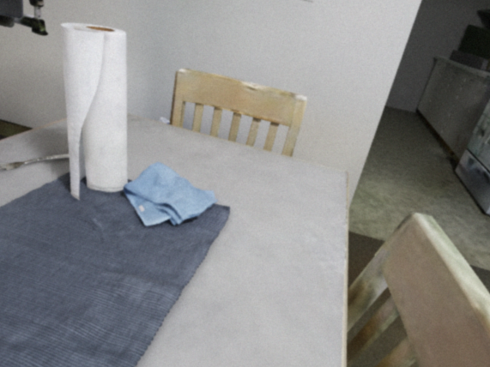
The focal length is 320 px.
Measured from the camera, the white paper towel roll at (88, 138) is 53.5cm away.
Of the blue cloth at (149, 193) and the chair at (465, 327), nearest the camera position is the chair.
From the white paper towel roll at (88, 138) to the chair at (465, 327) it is 58.3cm.
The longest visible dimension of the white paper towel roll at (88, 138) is 28.0cm.
